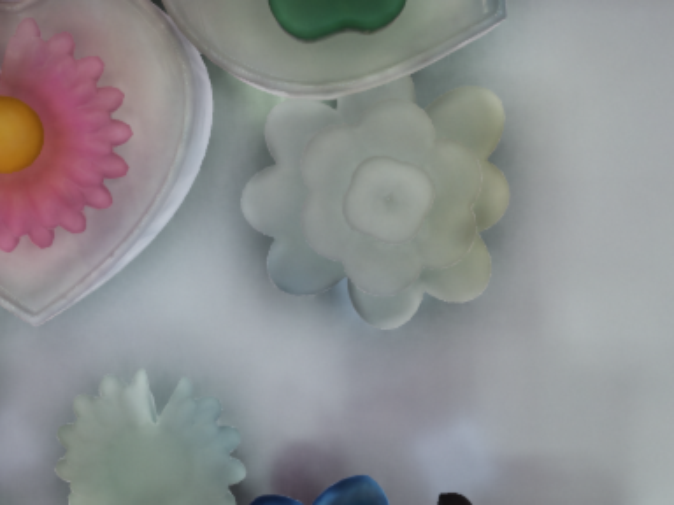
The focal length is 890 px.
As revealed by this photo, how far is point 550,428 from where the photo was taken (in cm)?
13.6

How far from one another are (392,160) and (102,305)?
0.05 metres

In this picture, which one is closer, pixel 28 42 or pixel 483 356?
pixel 28 42

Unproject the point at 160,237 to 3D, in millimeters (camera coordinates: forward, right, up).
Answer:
(132, -26, 2)

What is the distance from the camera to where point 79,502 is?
134 millimetres

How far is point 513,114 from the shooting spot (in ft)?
0.43

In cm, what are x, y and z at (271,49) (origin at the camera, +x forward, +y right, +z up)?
(11.2, -0.8, 2.6)

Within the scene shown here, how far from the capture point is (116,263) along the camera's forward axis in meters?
0.12

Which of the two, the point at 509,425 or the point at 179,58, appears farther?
the point at 509,425

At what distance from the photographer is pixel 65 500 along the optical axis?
0.14m

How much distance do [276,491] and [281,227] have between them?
42mm

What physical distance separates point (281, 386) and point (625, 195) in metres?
0.06

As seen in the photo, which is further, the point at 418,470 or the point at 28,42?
the point at 418,470

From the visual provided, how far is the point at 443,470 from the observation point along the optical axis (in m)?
0.14

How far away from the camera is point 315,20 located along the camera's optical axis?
0.10 metres

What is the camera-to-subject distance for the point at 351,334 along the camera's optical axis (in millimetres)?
134

